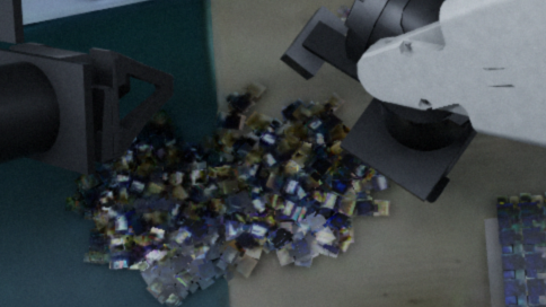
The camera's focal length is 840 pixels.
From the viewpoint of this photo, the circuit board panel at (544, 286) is 60.7 cm away.
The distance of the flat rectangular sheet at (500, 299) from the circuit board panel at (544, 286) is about 3.2 cm.
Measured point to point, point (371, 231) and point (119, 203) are 20.6 cm apart.
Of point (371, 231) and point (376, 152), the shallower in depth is point (376, 152).
